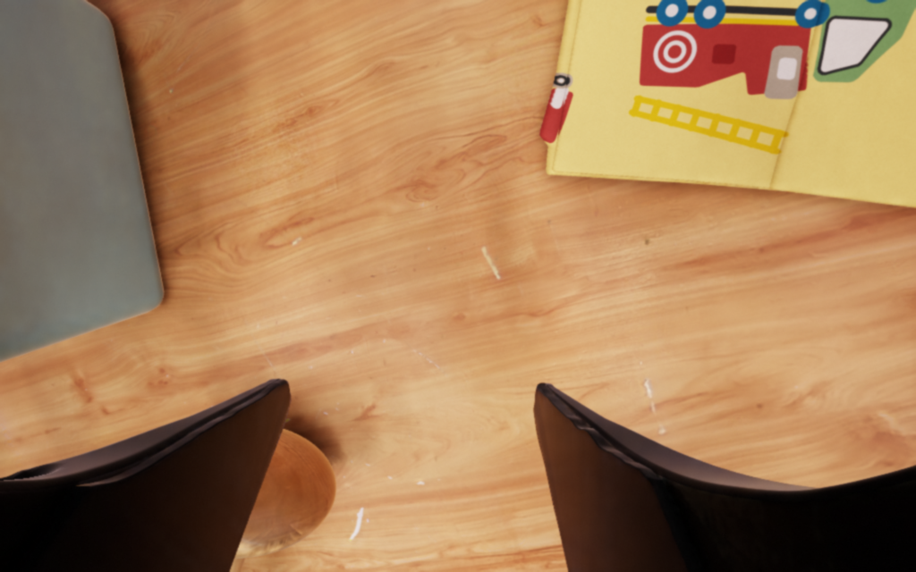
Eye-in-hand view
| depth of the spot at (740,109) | 25 centimetres. |
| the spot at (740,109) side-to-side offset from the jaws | Right 19 centimetres. |
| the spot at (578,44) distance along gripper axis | 21 centimetres. |
